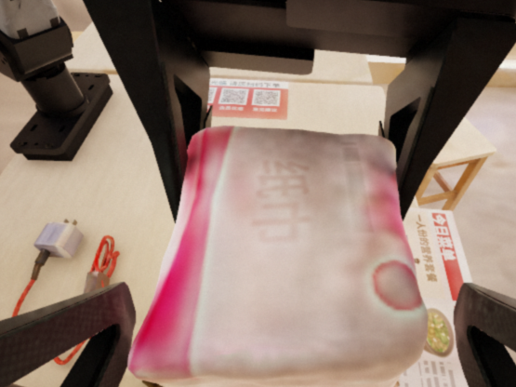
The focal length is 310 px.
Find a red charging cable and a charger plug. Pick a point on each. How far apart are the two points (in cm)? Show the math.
Red charging cable: pixel (101, 281), depth ≈ 32.7 cm
Charger plug: pixel (58, 244), depth ≈ 34.0 cm
Difference across the image ≈ 6.8 cm
Depth difference = 34.0 - 32.7 = 1.3 cm
Straight-line distance = √(difference across the image² + depth difference²) = √(6.8² + 1.3²) = 6.9 cm
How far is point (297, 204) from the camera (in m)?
0.10
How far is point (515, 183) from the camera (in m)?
1.53
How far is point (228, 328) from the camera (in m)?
0.08
